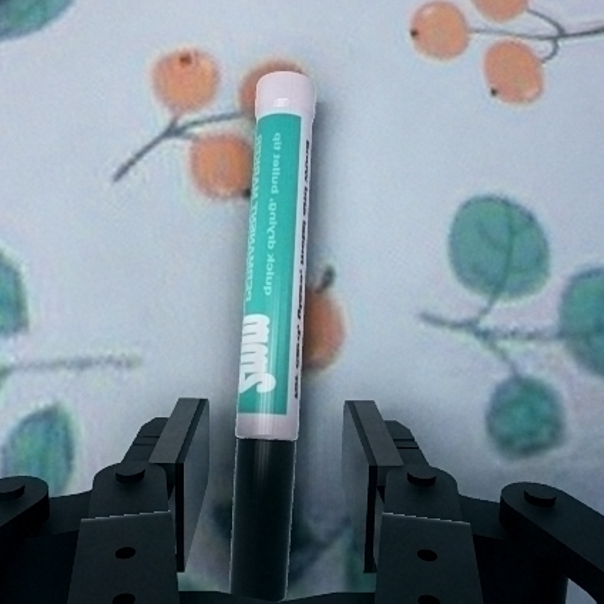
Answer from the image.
<question>Depth of the white teal marker at pixel [272, 261] from the viewer?</question>
<answer>6.5 inches from the camera.</answer>
<question>How much is the distance from the surface at [87, 155] to the white teal marker at pixel [272, 261]?</question>
<answer>About 2.7 inches, straight-line.</answer>
<question>How do the surface at [155, 557] and the surface at [175, 251] compare, which is closer to the camera?</question>
<answer>Closer: the surface at [155, 557]</answer>
<question>Looking at this photo, what's the depth of the surface at [121, 299]?</question>
<answer>Approximately 7.0 inches.</answer>
<question>Please tell me whether the surface at [272, 231] or the surface at [412, 550] is farther from the camera.</question>
<answer>The surface at [272, 231] is the farther one.</answer>
<question>Please report the distance between the lens and the surface at [87, 155].</question>
<answer>7.4 inches or so.</answer>
